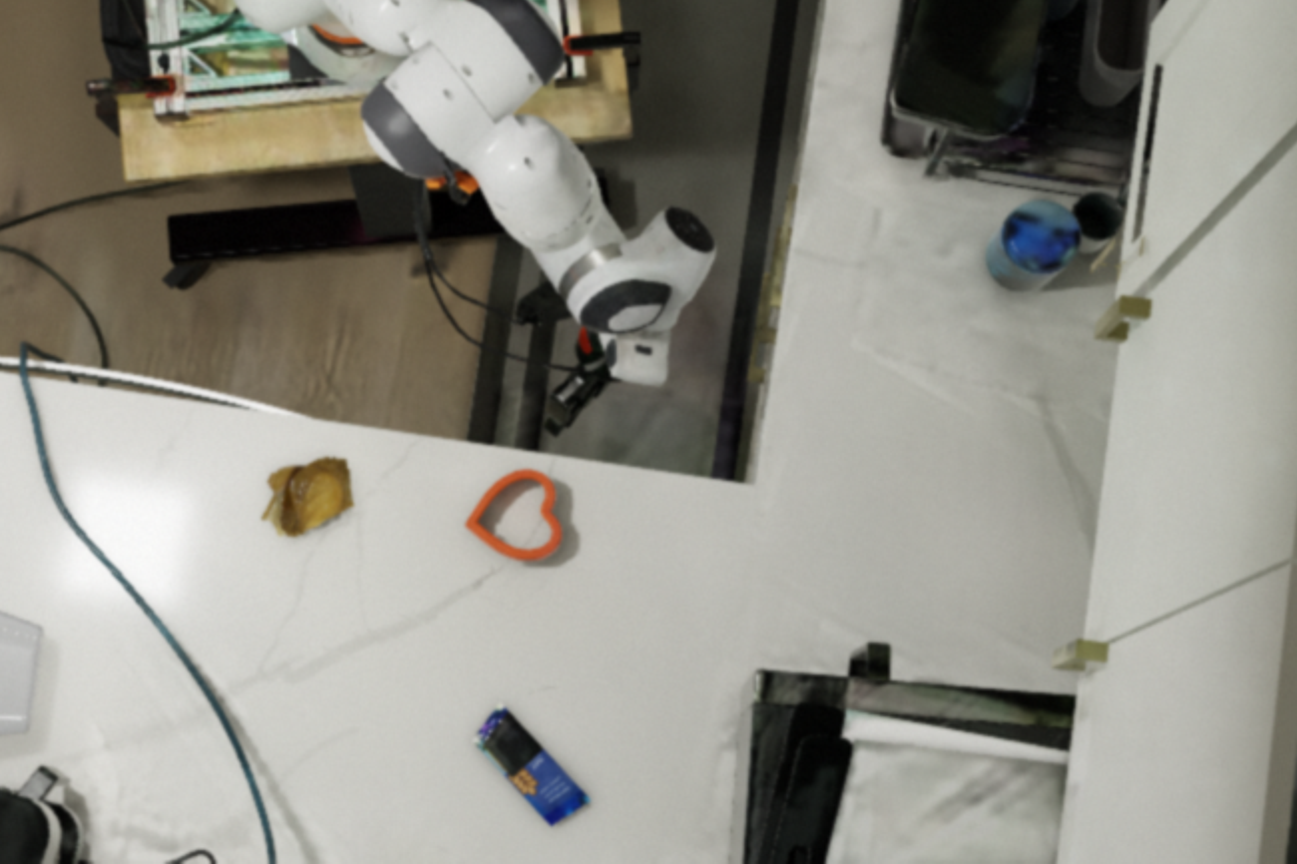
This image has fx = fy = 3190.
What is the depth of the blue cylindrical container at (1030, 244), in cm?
344.2
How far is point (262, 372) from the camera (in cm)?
447.2
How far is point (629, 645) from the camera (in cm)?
349.7
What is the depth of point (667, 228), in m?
3.503
